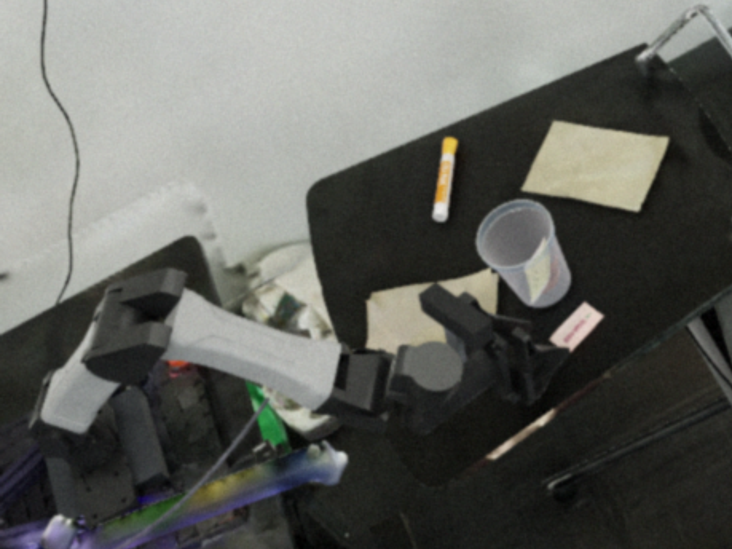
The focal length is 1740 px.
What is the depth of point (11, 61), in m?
2.763
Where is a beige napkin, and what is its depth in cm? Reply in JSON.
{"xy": [597, 161], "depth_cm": 214.3}
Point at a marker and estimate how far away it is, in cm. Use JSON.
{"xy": [447, 169], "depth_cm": 219.9}
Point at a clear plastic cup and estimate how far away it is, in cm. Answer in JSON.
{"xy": [528, 276], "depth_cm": 199.1}
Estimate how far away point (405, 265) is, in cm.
216.3
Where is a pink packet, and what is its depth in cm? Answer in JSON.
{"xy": [573, 324], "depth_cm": 202.9}
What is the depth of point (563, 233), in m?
2.106
